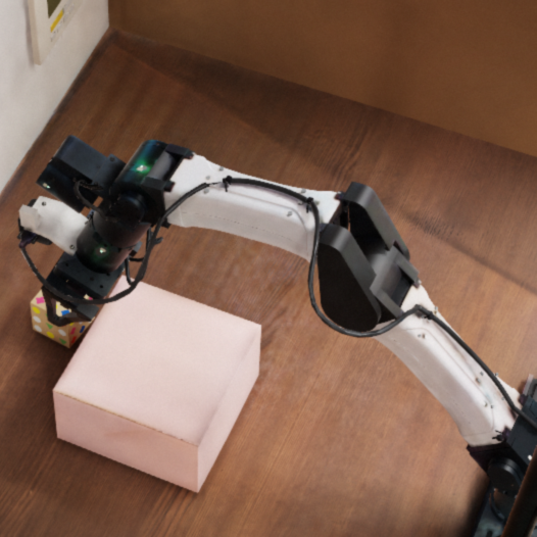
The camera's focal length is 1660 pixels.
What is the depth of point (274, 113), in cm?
226.7
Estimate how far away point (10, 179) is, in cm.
219.0
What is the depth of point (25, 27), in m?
2.07
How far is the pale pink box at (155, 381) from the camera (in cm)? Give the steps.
Physical span ≈ 20.7 cm
Opposite edges: (123, 463), (188, 299)
Span in the image = √((188 − 123)² + (463 − 299)²) = 176 px
Depth = focal length × physical span ÷ span in the image = 1660 × 20.7 ÷ 176 = 195.2 cm
